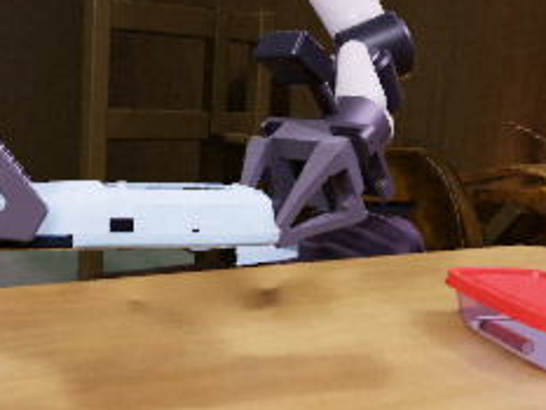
Using depth, how far is the spot at column 310, row 188 from the spot at column 132, row 404? Answer in a sentence.
The straight-line distance between the spot at column 310, row 188 and the spot at column 132, row 404 is 21 centimeters.
Guess how far the spot at column 453, row 383 is from the lens. Answer in a sentence.
The spot at column 453, row 383 sits 41 centimeters from the camera.
How much distance separates the camera from the spot at column 132, row 404? Answer in a sentence.
The estimated depth of the spot at column 132, row 404 from the camera is 34 centimeters.
Can you tell how far the spot at column 261, row 223 is from the camera? Answer in a sentence.
The spot at column 261, row 223 appears at a camera distance of 27 centimeters.
How far off is the spot at column 427, row 397 from whoever took this picture? Answer in a sentence.
The camera is separated from the spot at column 427, row 397 by 39 centimeters.
How far away does the spot at column 413, row 256 sit from the point where this was shot? Answer in a sentence.
In this image, the depth of the spot at column 413, row 256 is roughly 75 centimeters.
Could you estimate how far the spot at column 310, row 188 is from the camera? Answer in a sentence.
In this image, the depth of the spot at column 310, row 188 is roughly 49 centimeters.
